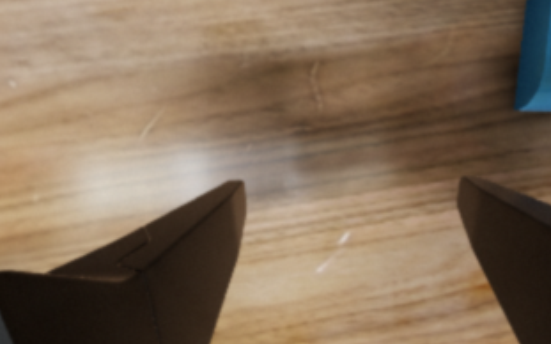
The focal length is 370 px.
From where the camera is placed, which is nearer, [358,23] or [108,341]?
[108,341]

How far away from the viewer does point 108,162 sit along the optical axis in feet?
0.575

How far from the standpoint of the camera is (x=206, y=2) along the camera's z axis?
0.156 m

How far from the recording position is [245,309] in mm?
184

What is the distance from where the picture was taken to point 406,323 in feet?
0.584

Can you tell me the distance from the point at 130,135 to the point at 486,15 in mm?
161

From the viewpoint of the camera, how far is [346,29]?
0.151 m

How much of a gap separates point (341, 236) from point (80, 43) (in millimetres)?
136

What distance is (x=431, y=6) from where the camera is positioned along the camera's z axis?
145 mm

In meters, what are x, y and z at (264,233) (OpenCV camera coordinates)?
(-0.003, 0.027, 0.175)

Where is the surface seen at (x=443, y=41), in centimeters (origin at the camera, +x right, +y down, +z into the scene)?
(7.3, -5.6, 14.7)

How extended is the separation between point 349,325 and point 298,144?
91mm

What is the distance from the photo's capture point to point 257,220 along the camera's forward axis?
6.86 inches

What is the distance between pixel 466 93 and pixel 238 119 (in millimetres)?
101

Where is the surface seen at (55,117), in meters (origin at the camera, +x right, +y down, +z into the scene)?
(-0.089, -0.024, 0.173)

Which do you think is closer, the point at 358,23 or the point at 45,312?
the point at 45,312

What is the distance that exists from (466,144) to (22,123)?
0.190 meters

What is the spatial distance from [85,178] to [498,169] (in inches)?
7.18

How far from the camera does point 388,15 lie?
0.484 feet

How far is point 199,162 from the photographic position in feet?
0.561

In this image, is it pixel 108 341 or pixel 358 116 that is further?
pixel 358 116
